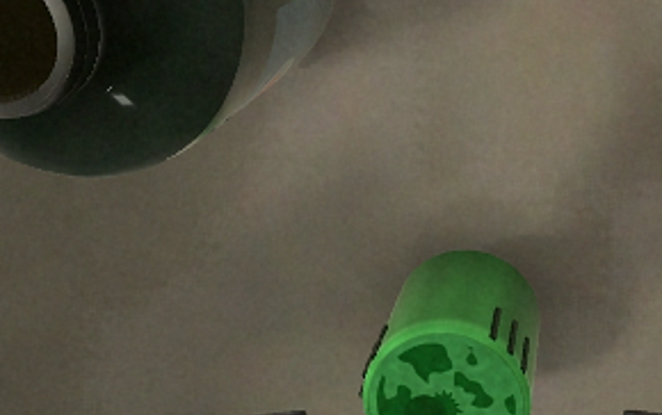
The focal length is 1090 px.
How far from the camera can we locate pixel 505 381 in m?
0.23

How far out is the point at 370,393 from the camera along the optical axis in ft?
0.78

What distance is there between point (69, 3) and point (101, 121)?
0.087 ft

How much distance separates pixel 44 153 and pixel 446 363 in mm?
93

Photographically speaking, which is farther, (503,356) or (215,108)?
(503,356)

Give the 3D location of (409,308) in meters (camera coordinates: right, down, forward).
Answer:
(0.018, 0.023, 0.246)

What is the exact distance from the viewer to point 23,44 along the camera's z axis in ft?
0.74

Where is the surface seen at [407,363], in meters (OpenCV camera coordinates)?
(0.016, 0.033, 0.234)

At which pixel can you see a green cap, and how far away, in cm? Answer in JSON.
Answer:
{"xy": [457, 306], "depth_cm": 23.9}

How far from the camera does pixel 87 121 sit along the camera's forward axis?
0.607 ft

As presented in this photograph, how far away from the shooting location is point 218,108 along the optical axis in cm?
18.8

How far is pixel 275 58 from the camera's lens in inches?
8.20

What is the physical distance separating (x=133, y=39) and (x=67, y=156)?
2.6 centimetres

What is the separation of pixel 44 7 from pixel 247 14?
70 millimetres

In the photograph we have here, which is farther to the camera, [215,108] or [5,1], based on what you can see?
[5,1]

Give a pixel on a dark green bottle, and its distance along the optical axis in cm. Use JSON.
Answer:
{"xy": [135, 44], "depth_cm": 17.8}

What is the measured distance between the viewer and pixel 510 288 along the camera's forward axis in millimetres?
257

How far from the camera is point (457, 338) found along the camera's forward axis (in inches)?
9.05
